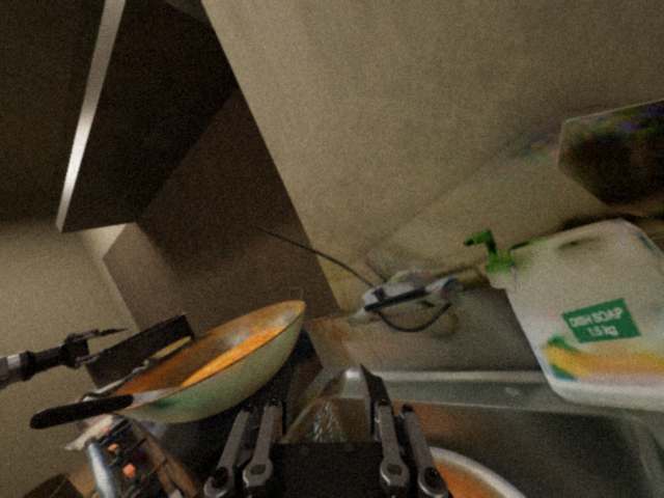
| depth reading for the black-handled ladle at pixel (52, 417) | 29.8 cm |
| foreground pick, the long metal rod at pixel (97, 454) vs the white detergent bottle at pixel (616, 340) | The white detergent bottle |
| the large wok at pixel (211, 390) depth (from camera) | 44.2 cm |
| farther from lens, the surface at (653, 331) or the surface at (159, 187) | The surface at (159, 187) |
| the surface at (337, 334) vs the surface at (363, 417) nearer camera | The surface at (363, 417) |
| real distance the long metal rod at pixel (97, 454) to the black-handled ladle at pixel (52, 417) | 84.7 cm |
| the surface at (84, 205) depth estimate | 129.7 cm |
